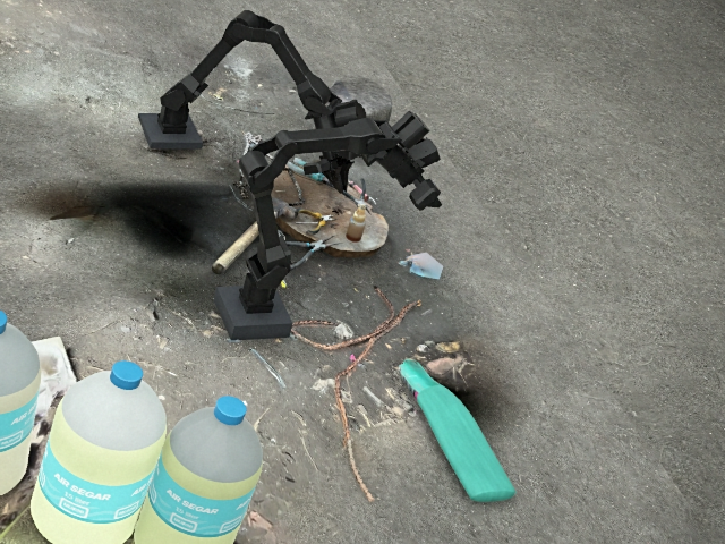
(1) distance from camera to the grey pliers located at <307, 255>?
Solution: 3.35 m
(2) From where this photo was taken, how far away is the brownish bottle located at <358, 218>?
Solution: 3.38 m
(3) How far into the scene is the large plastic bottle located at <205, 469>, counting from the camera?
Solution: 2.33 m
(4) What's the range from the camera to the spot at <722, 109>?
Solution: 4.83 m
(5) Need depth of the spot at <580, 60> from the camera.
Solution: 4.84 m
(6) Need depth of the spot at <461, 228> from the camera.
Solution: 3.72 m
(7) Say how far the plastic scrap located at <421, 265> is from the brownish bottle located at <358, 218>.
Solution: 0.23 m
(8) Is it the plastic scrap located at <421, 265> or the spot at <225, 414> that's farther from the camera?
Solution: the plastic scrap located at <421, 265>
